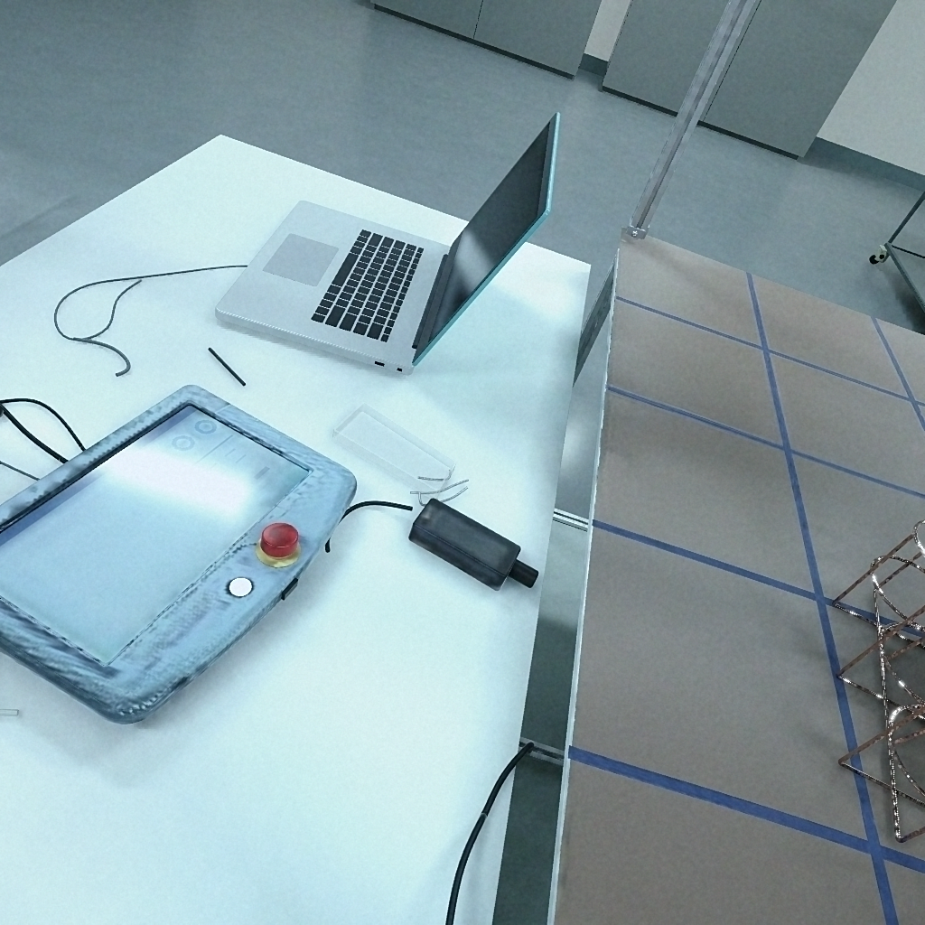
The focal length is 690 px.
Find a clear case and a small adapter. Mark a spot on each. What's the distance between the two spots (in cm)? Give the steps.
Clear case: at (412, 450), depth ≈ 80.2 cm
Small adapter: at (456, 531), depth ≈ 70.0 cm
Difference in the image plane ≈ 9.9 cm
Depth difference = 80.2 - 70.0 = 10.2 cm
Distance = sqrt(difference in the image plane^2 + depth difference^2) = sqrt(9.9^2 + 10.2^2) = 14.2 cm
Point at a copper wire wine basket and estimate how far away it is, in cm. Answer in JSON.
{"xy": [878, 644], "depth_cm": 58.0}
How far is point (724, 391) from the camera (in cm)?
92.2
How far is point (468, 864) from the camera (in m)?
0.511
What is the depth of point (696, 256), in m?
1.216
